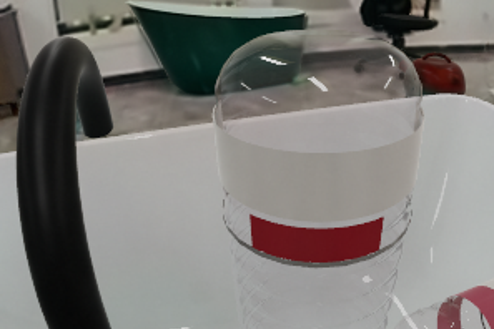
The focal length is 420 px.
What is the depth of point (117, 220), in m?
0.860
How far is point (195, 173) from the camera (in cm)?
87.8
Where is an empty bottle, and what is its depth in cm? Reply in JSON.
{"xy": [355, 137], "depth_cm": 9.8}
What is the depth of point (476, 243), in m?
0.873
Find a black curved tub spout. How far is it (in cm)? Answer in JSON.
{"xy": [65, 248], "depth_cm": 12.6}
